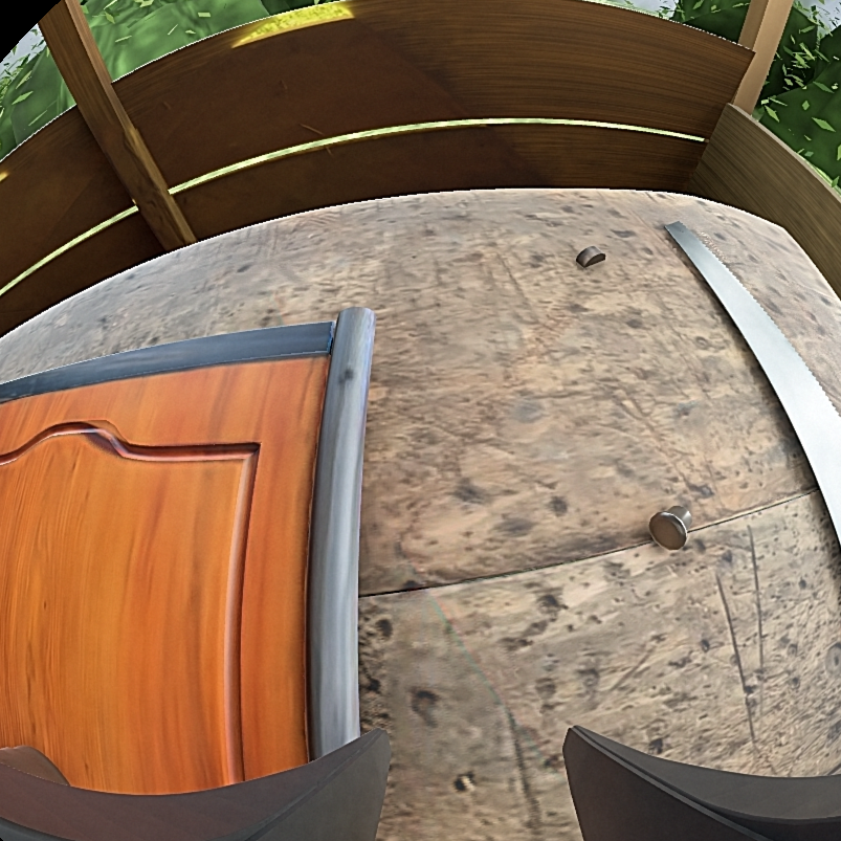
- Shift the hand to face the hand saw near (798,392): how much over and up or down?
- Translate 0.230 m right and 0.070 m up.
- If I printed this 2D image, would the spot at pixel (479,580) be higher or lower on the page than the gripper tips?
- The spot at pixel (479,580) is higher in the 2D image.
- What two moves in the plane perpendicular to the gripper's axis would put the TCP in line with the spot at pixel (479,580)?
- Move the gripper 0.003 m right and 0.014 m down.
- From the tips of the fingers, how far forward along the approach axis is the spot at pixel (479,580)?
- Approx. 0.097 m.
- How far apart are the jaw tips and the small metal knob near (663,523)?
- Close to 0.136 m.
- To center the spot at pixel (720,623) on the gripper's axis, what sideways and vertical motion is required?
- To line the gripper up with the spot at pixel (720,623) in its own frame, it should move 0.127 m right and 0.038 m down.
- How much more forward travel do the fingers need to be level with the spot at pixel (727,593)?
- About 0.087 m, forward only.
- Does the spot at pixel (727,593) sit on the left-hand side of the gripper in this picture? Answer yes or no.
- no
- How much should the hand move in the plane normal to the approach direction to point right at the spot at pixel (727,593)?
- The alignment correction needed for the spot at pixel (727,593) in the end effector's frame is 0.133 m right and 0.027 m down.
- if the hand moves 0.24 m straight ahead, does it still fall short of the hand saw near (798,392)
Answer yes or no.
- no
